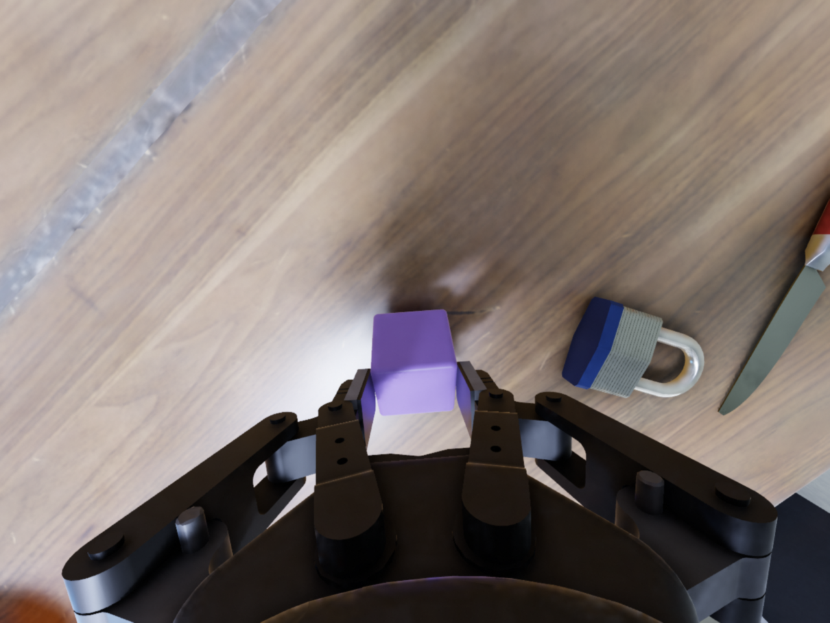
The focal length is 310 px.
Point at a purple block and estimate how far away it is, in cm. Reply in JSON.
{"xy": [425, 370], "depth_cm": 14.6}
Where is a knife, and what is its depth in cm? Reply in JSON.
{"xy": [792, 302], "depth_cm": 20.2}
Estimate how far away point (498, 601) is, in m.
0.024
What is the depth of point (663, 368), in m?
0.212
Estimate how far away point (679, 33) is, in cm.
17.4
